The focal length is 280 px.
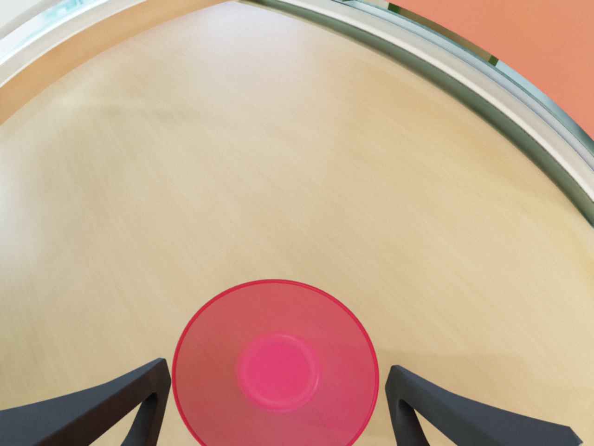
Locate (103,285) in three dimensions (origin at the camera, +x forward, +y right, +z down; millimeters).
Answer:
(177, -152, 49)

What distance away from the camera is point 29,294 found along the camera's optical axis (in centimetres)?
16.3

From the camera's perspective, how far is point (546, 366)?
15.4 centimetres

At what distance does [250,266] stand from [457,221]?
183mm

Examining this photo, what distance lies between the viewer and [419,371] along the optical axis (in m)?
0.161

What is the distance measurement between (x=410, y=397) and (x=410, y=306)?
4.54 inches

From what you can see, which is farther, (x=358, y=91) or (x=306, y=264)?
(x=358, y=91)

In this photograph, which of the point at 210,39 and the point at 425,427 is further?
the point at 210,39

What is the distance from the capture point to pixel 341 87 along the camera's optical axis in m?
0.308

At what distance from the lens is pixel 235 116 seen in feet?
0.890

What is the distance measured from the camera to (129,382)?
65mm

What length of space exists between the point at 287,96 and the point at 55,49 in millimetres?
476

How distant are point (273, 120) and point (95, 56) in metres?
0.440

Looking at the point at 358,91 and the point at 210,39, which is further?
the point at 210,39

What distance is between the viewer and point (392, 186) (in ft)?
0.776

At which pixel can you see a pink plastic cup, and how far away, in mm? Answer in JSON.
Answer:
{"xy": [290, 360], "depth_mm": 163}

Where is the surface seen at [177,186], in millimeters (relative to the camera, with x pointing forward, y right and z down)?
(225, -104, -32)

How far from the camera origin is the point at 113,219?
8.12 inches
